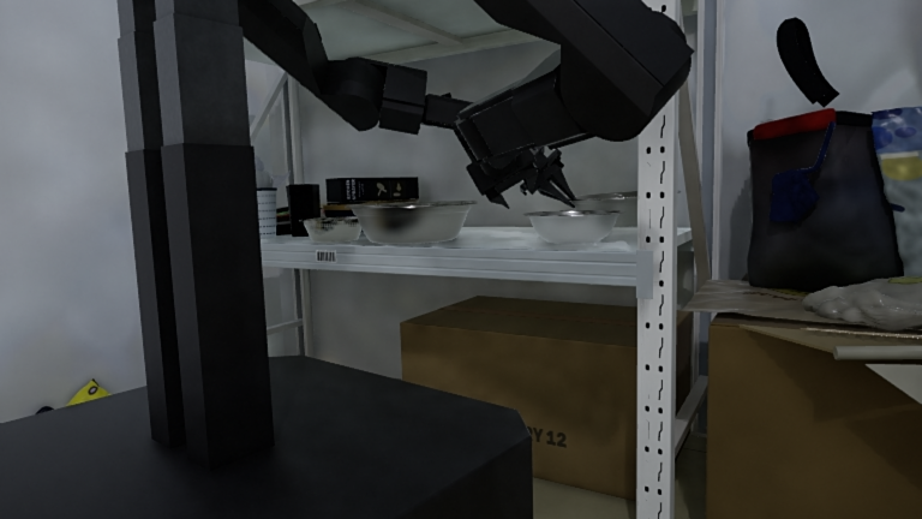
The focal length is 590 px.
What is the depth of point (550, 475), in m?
1.086
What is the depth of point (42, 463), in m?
0.676
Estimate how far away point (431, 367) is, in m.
1.194
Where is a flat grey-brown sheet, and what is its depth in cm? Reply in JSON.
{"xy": [720, 298], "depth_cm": 91.4}
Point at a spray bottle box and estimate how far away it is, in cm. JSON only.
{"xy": [377, 189], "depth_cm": 145.7}
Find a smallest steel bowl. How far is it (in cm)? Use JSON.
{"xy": [351, 232], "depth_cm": 116.5}
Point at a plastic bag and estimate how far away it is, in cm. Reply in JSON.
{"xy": [905, 296], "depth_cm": 74.1}
